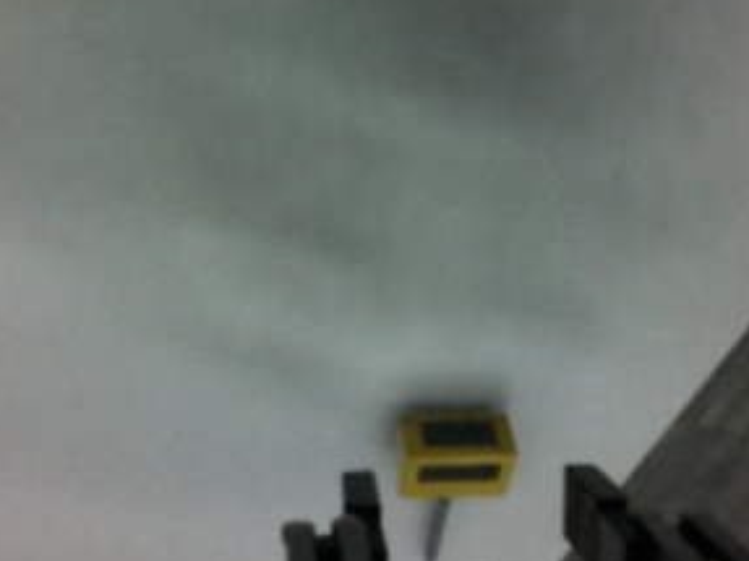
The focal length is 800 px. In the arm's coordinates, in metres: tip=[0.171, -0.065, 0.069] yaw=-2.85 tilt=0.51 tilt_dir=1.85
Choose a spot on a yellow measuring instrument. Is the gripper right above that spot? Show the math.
Yellow measuring instrument: at (465, 457)
Going straight down, the gripper lands at: (445, 398)
Offset right in the image ≈ 0.003 m
Offset up in the image ≈ -0.005 m
Image right, in the arm's axes = (cos(yaw), sin(yaw)) = (cos(-2.85), sin(-2.85)) = (-0.958, -0.287)
Image up, in the arm's axes = (-sin(yaw), cos(yaw)) = (0.287, -0.958)
Move = offset right * image right + offset up * image up = 0.003 * (-0.958, -0.287) + (-0.005) * (0.287, -0.958) = (-0.004, 0.004) m
Target = tip + move = (0.171, -0.065) + (-0.004, 0.004) = (0.167, -0.061) m
Length of the move = sqrt((-0.004)^2 + 0.004^2) = 0.006 m
Lined up (within 0.02 m)? 0.006 < 0.02, so yes
